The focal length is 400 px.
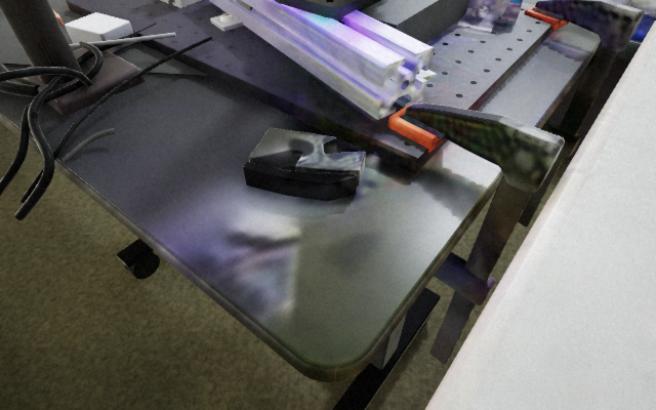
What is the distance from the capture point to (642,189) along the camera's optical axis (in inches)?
8.56

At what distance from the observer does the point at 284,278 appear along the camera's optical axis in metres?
0.20

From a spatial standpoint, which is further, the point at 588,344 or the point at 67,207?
the point at 67,207

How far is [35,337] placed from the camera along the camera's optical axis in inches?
37.69

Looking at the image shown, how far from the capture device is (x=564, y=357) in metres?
0.15

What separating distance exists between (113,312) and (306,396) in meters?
0.53

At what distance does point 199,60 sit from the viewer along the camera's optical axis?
0.34m

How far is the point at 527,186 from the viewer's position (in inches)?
9.23

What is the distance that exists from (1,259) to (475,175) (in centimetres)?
133.8

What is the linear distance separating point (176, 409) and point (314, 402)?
0.950ft

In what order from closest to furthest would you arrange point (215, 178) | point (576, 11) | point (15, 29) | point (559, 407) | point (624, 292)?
point (559, 407) → point (624, 292) → point (215, 178) → point (15, 29) → point (576, 11)

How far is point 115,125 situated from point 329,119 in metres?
0.16

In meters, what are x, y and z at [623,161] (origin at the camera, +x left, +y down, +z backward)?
(-0.173, -0.025, -0.234)

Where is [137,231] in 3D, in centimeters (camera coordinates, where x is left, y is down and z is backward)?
(11.2, 1.5, -23.6)

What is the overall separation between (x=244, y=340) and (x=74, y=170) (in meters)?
0.77

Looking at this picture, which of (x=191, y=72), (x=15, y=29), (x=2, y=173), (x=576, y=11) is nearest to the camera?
(x=15, y=29)

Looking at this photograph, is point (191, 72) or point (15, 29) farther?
point (191, 72)

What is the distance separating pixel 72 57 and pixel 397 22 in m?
0.26

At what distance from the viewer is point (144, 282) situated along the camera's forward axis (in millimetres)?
1065

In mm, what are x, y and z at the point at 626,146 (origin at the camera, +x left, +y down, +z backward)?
(-182, -36, -244)

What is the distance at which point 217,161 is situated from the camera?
269mm

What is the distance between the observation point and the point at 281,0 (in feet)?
1.06

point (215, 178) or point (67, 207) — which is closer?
point (215, 178)
